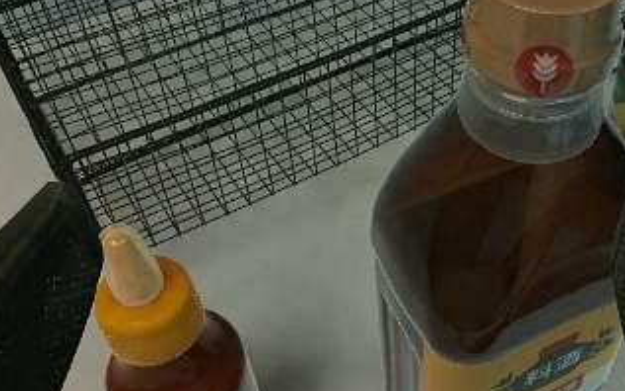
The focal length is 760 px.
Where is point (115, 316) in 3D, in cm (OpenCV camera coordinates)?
(-5.9, 3.7, 25.0)

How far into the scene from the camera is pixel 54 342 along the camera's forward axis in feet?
0.47

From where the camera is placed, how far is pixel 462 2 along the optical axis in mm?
378

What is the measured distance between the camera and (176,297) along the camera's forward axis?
25.3 centimetres

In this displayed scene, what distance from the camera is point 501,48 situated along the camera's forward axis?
153 millimetres

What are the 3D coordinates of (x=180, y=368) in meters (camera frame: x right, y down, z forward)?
(-0.043, 0.058, 0.271)

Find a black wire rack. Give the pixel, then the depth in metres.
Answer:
(60, 153), 0.409 metres

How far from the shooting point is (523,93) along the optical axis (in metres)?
0.16

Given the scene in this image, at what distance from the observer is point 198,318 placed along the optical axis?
0.866 ft

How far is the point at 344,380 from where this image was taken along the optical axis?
0.38 m

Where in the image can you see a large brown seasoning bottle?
[535,281]

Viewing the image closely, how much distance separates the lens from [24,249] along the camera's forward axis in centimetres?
13.4
